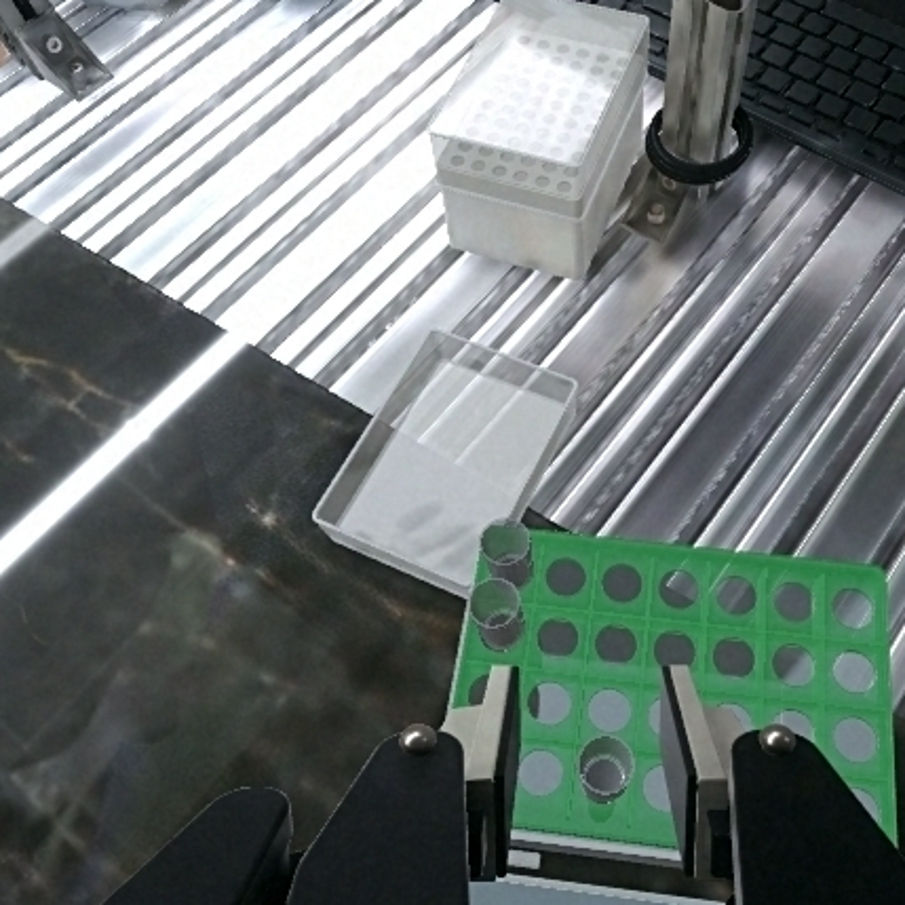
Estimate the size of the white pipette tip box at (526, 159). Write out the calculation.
Actual span: about 13.7 cm
Edges: (500, 261), (569, 0)
Span in pixels = sqrt((569 - 500)^2 + (261 - 0)^2) = 270 px
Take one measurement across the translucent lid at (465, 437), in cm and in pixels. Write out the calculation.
Actual span: about 11.9 cm
Edges: (386, 563), (516, 358)
Span in pixels = sqrt((516 - 386)^2 + (563 - 358)^2) = 243 px
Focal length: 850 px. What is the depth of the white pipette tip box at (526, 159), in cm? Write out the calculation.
Depth = focal length * actual span / span in pixels = 850 * 13.7 / 270 = 43.1 cm
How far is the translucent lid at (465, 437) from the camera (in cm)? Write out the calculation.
Depth = focal length * actual span / span in pixels = 850 * 11.9 / 243 = 41.6 cm
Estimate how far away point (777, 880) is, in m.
0.088
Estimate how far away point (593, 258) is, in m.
0.475
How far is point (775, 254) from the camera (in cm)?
47.4
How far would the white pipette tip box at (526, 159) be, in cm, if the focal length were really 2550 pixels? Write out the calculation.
Depth = focal length * actual span / span in pixels = 2550 * 13.7 / 270 = 129.4 cm
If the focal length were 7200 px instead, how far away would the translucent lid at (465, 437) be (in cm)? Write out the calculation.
Depth = focal length * actual span / span in pixels = 7200 * 11.9 / 243 = 352.6 cm
